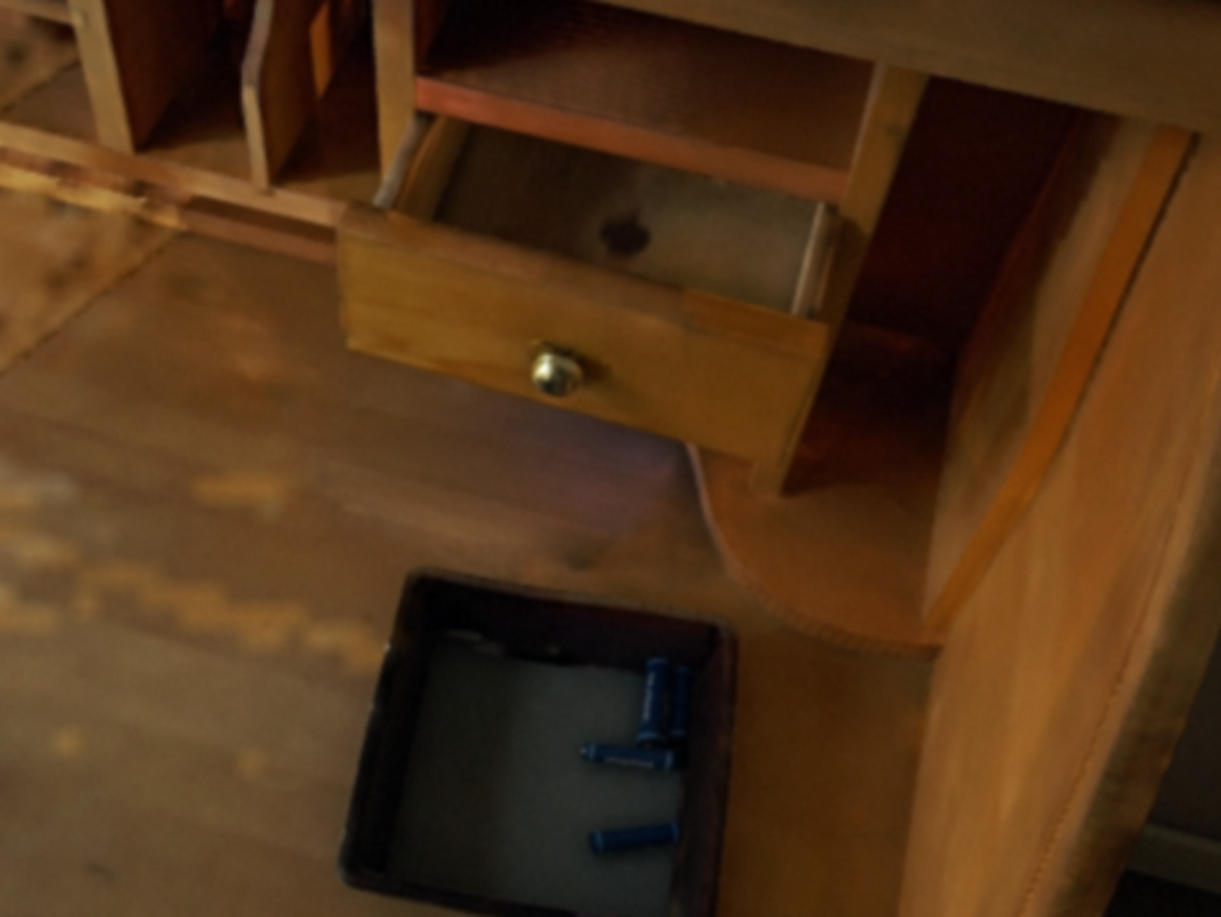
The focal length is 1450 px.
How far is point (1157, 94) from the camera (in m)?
0.48
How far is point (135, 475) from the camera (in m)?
0.82
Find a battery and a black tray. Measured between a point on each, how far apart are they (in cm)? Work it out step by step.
Battery: pixel (660, 709), depth ≈ 73.6 cm
Black tray: pixel (470, 784), depth ≈ 72.6 cm
Difference across the image ≈ 10.3 cm
Depth difference = 73.6 - 72.6 = 1.0 cm
Total distance = sqrt(difference across the image^2 + depth difference^2) = sqrt(10.3^2 + 1.0^2) = 10.3 cm
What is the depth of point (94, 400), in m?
0.84
